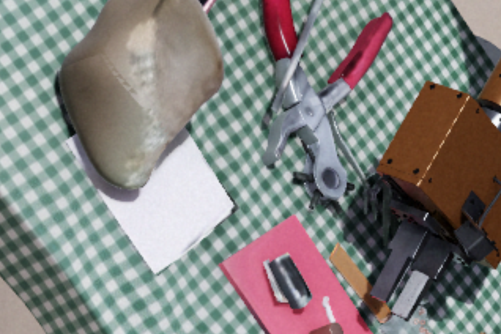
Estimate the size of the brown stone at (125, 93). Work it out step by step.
Actual size ≈ 13.5 cm
Edges: (83, 148), (198, 0)
Apparent size = √((198 − 83)² + (148 − 0)²) = 187 px
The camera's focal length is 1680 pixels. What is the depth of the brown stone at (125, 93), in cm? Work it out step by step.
Distance = focal length × actual size / apparent size = 1680 × 13.5 / 187 = 121.3 cm
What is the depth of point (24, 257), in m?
1.20
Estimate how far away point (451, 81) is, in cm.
152.3
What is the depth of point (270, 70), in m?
1.37
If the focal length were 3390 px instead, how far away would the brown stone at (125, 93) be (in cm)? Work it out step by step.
Distance = focal length × actual size / apparent size = 3390 × 13.5 / 187 = 244.7 cm
